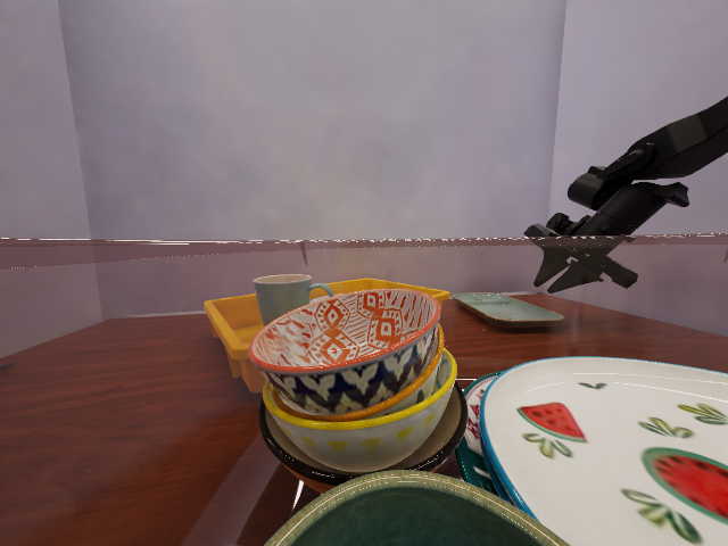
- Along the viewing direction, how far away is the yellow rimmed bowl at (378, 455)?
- Looks like 0.104 meters.
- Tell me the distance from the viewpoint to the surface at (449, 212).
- Roughly 0.668 meters.
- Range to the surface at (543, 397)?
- I'd estimate 0.175 meters.
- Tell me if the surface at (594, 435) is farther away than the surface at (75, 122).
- Nope.
